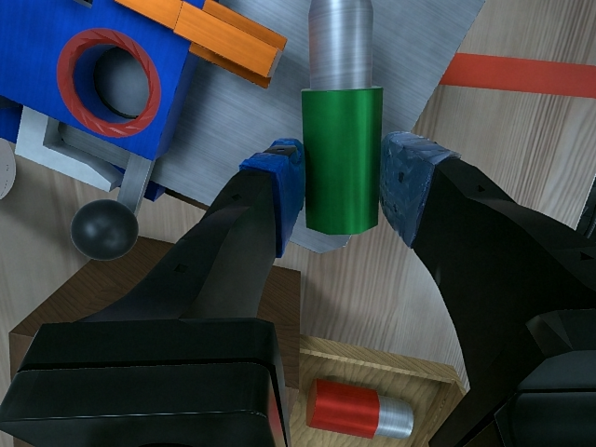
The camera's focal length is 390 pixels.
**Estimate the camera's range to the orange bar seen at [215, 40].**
0.099 m

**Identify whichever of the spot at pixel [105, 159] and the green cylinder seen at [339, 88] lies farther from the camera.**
The spot at pixel [105, 159]

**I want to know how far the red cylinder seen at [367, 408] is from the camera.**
0.236 m

